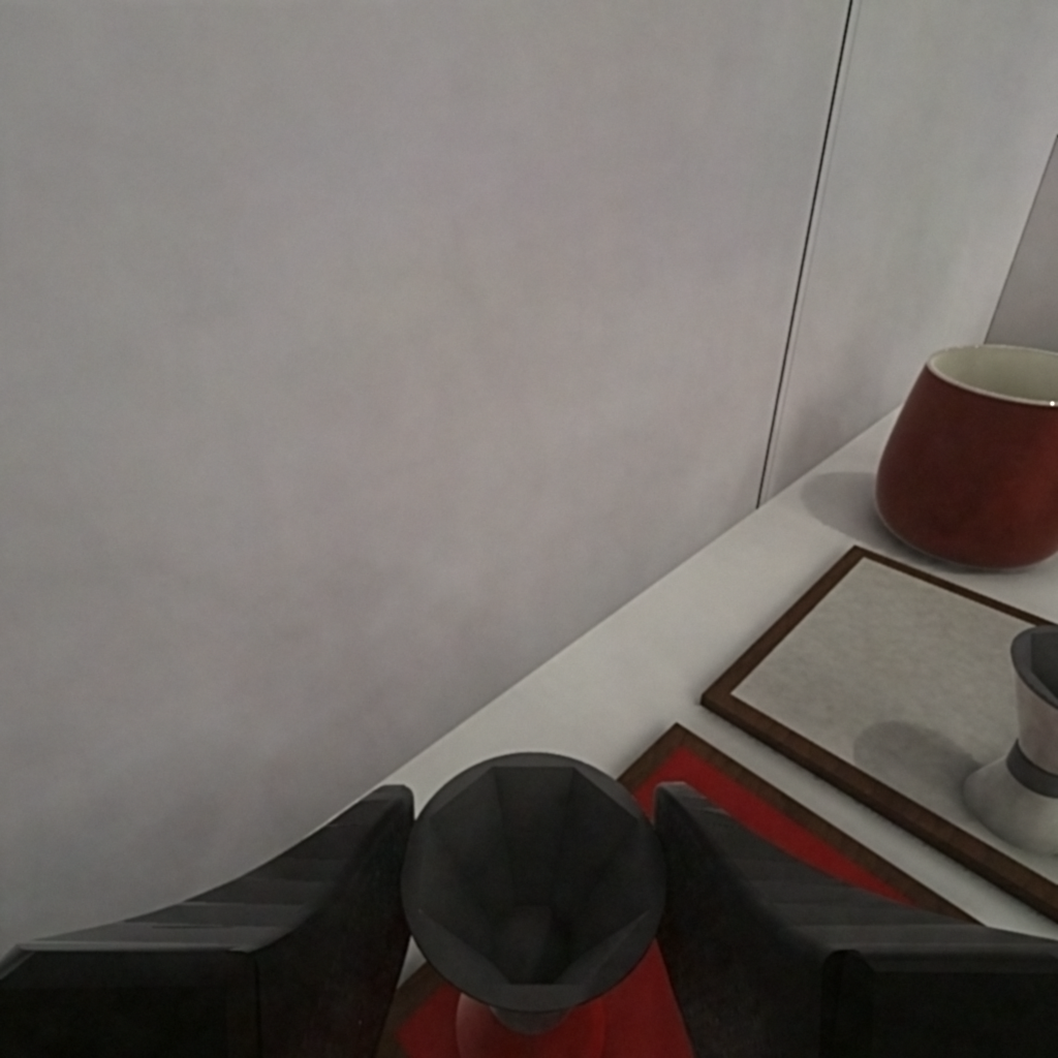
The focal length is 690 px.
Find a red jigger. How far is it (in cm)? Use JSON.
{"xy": [558, 891], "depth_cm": 12.8}
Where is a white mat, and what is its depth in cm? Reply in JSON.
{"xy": [823, 681], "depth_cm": 26.8}
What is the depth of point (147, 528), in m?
0.150
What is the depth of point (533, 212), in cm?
19.3
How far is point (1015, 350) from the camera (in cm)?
34.7
